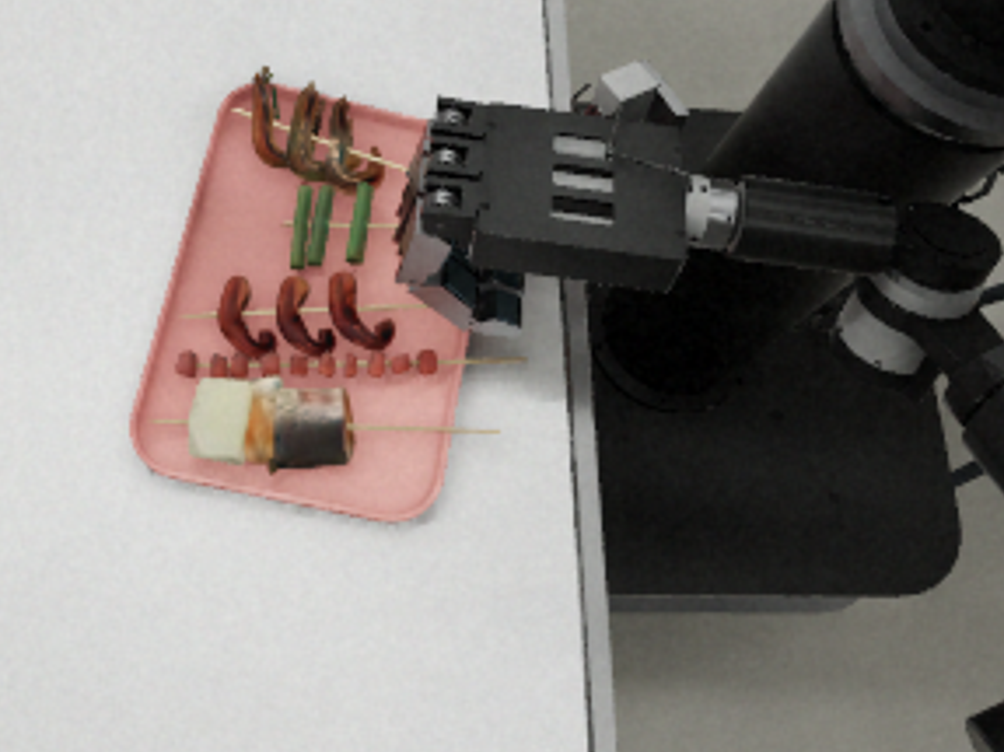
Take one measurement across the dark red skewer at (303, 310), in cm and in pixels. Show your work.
Real size ~ 5.5 cm
Edges: (302, 276), (306, 353)
Size in pixels = sqrt((306 - 302)**2 + (353 - 276)**2) = 77 px
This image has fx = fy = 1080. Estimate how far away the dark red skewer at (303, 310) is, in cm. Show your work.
Distance = focal length * real size / size in pixels = 1080 * 5.5 / 77 = 77.1 cm
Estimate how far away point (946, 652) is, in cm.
148.5
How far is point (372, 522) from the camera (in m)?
0.720
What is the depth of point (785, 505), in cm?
111.9
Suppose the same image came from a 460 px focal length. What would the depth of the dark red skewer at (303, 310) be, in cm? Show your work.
Distance = focal length * real size / size in pixels = 460 * 5.5 / 77 = 32.9 cm
